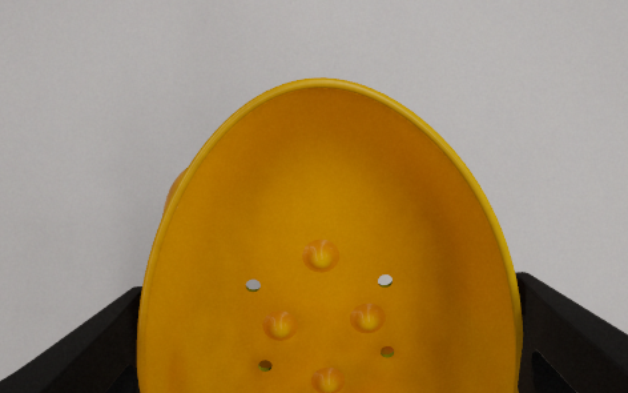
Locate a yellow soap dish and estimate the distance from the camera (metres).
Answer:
[236, 356], 0.139 metres

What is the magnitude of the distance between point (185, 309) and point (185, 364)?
13 mm

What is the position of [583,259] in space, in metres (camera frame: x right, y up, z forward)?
(0.131, -0.030, 0.264)

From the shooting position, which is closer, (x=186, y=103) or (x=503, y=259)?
(x=503, y=259)

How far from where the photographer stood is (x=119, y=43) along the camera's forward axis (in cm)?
30.0

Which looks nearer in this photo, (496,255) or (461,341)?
(496,255)

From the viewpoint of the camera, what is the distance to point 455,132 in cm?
27.7

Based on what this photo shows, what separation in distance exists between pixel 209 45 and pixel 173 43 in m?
0.021

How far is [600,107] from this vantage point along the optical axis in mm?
272

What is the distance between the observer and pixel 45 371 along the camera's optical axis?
0.243ft

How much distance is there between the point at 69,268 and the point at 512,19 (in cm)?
26.9

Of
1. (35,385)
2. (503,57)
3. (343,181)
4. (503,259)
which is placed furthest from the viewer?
(503,57)

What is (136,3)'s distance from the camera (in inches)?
11.91

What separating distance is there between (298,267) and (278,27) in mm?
197

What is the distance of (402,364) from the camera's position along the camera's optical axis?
0.141 meters

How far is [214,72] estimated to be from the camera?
293 mm

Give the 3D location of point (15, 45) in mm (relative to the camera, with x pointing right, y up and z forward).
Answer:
(-171, 86, 306)

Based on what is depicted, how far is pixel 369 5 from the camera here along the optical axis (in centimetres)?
29.0
